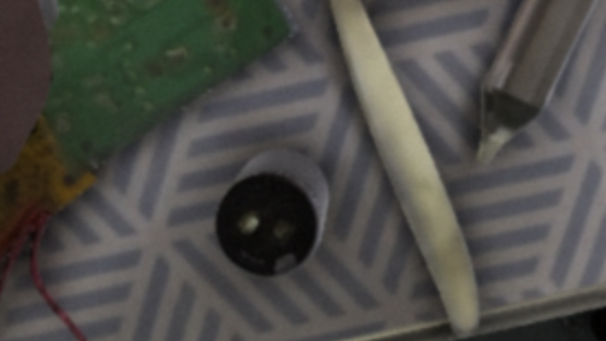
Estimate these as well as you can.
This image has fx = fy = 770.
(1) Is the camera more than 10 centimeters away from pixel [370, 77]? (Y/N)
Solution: Y.
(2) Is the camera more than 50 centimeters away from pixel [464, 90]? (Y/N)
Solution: N.
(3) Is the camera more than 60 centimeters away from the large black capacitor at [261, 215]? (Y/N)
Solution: N.
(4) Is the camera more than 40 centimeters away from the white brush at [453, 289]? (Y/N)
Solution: N.
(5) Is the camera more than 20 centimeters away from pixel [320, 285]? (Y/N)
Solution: Y.
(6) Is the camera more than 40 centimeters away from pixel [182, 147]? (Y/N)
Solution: N.
